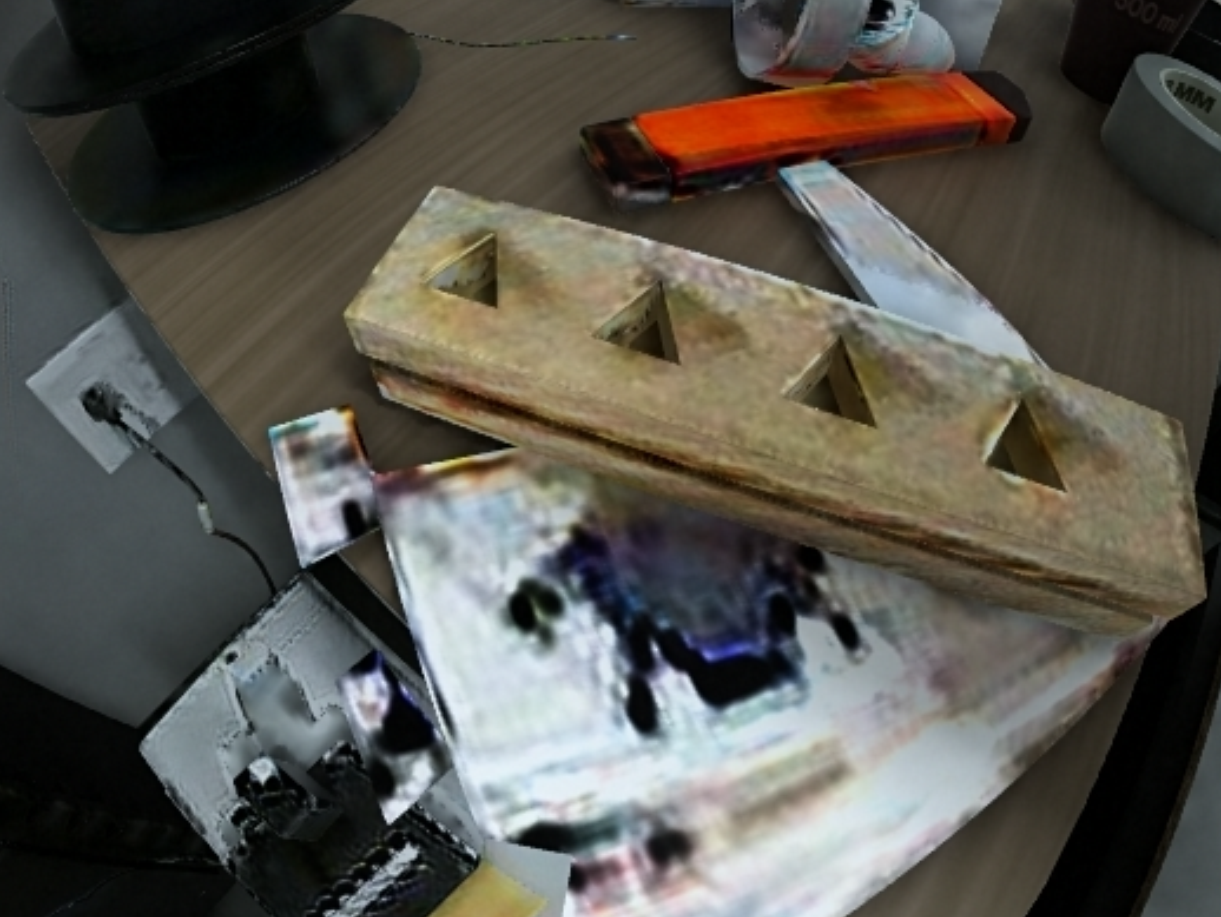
- grip width for the tan block at (559,328): 6.4 cm
